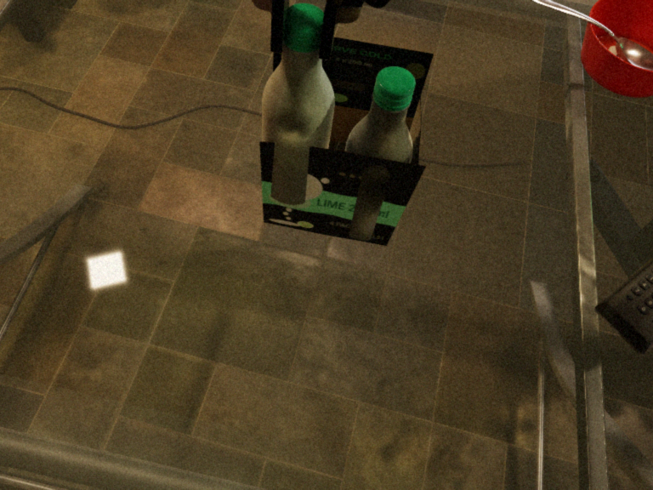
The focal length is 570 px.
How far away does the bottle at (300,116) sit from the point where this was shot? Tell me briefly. 37.1 centimeters from the camera.
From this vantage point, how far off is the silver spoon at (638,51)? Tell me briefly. Depth: 63.4 centimeters.
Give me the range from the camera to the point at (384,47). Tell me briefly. About 37.7 centimeters.
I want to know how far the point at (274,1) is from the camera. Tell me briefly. Estimated at 31.1 centimeters.
